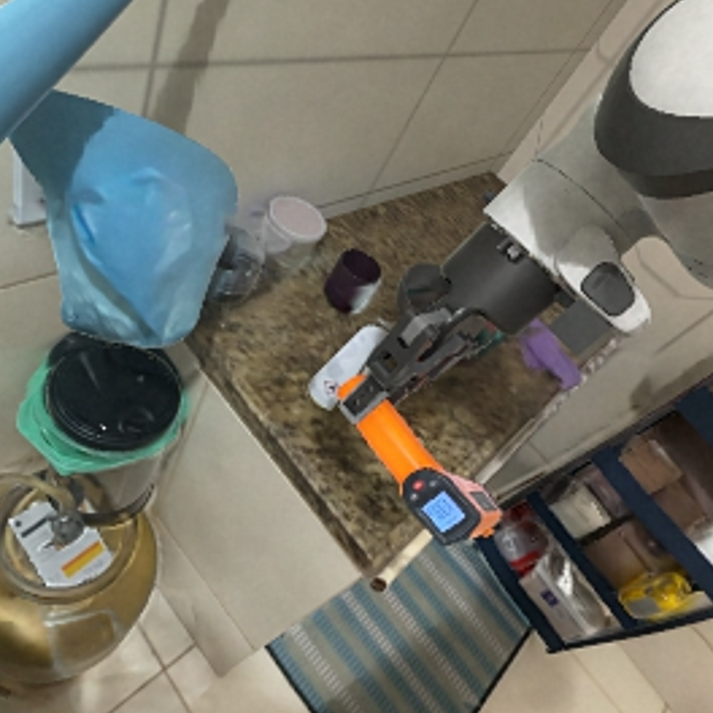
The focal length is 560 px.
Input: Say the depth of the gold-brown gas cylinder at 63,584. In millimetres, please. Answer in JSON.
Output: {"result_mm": 905}
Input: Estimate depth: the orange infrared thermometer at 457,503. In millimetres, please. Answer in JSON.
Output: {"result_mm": 420}
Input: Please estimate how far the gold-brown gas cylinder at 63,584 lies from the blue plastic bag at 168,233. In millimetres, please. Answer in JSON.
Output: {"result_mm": 724}
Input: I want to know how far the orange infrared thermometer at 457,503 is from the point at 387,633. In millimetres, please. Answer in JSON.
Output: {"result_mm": 1361}
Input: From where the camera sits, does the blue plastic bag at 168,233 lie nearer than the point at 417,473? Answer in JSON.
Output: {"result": false}
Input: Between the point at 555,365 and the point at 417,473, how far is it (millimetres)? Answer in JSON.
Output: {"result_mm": 850}
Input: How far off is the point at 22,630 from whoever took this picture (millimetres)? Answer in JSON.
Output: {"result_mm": 887}
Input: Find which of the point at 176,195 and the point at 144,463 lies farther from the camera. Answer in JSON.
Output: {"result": "point at 144,463"}
